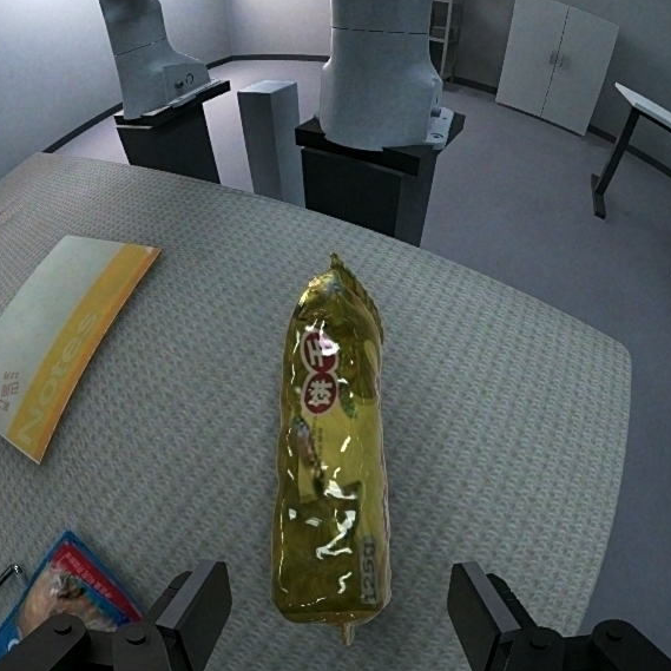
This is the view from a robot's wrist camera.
Prompt: Depth of the gold biscuit bag at x=310, y=517 from the viewer?
A) 5.6 centimeters B) 12.1 centimeters
Response: B

Prompt: i need the depth for point x=481, y=579
A) 7.6 centimeters B) 13.7 centimeters
Response: A

Prompt: I'm trying to tell which is farther from the camera, the silver wire stand at x=19, y=571 or the notebook at x=59, y=297.
A) the silver wire stand B) the notebook
Response: B

Prompt: Compute the depth of point x=303, y=162 in camera coordinates.
A) 12.4 centimeters B) 18.6 centimeters C) 42.1 centimeters D) 28.0 centimeters
Response: C

Prompt: From the camera's point of view, is point x=343, y=205 or point x=90, y=339 farther away?
A) point x=343, y=205 B) point x=90, y=339
Response: A

